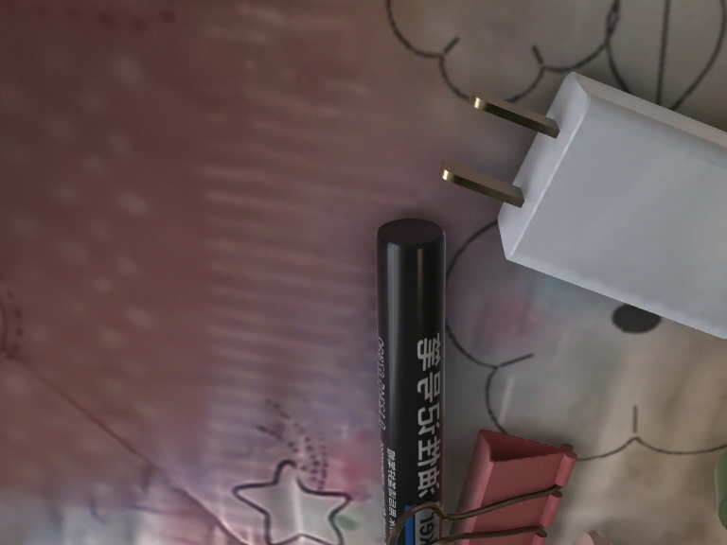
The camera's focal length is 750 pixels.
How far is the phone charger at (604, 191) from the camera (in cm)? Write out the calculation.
Actual size ≈ 3.2 cm
Edge pixels: (571, 282), (639, 97)
Size in pixels = √((639 - 571)² + (282 - 97)²) = 197 px
Depth = focal length · actual size / size in pixels = 750 · 3.2 / 197 = 12.2 cm
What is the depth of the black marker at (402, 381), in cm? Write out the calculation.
Actual size ≈ 1.3 cm
Edge pixels: (378, 381), (444, 381)
Size in pixels = 444 - 378 = 66 px
Depth = focal length · actual size / size in pixels = 750 · 1.3 / 66 = 14.8 cm
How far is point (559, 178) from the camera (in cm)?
12.0
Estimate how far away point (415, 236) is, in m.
0.139
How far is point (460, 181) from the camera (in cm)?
12.8
